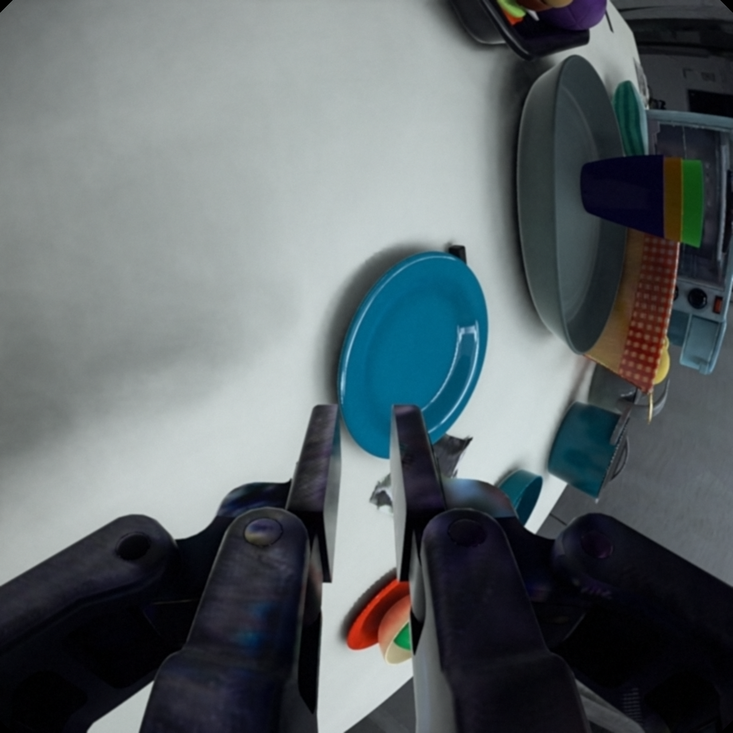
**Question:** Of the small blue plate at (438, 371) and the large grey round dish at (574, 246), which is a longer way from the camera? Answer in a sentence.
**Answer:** The large grey round dish lies farther out.

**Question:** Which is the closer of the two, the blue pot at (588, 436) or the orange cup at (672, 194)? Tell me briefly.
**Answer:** Should be the orange cup.

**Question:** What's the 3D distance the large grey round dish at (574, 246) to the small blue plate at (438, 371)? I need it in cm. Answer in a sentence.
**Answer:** The distance is about 20.3 centimetres.

